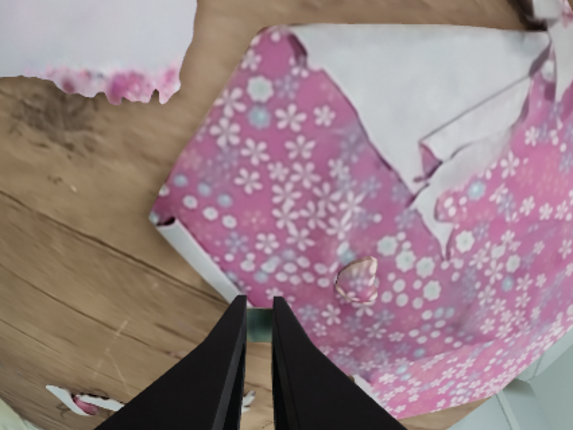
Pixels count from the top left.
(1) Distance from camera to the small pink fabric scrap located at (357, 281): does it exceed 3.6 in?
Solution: yes
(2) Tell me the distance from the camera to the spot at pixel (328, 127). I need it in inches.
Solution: approx. 4.8 in
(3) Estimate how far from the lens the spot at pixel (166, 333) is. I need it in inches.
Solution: approx. 6.8 in
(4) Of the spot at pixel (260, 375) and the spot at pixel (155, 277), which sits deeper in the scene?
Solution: the spot at pixel (260, 375)
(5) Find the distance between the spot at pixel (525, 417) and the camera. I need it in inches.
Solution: approx. 51.6 in
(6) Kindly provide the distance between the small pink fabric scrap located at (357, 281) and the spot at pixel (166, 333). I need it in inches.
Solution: approx. 3.9 in
